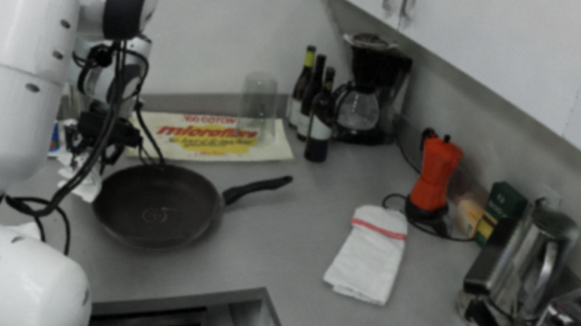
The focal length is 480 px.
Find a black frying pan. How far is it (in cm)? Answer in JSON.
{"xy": [151, 211], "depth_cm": 111.9}
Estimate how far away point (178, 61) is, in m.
1.495
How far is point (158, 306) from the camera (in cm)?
89.4
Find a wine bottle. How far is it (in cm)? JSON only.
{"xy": [317, 123], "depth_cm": 142.9}
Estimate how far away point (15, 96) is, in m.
0.339
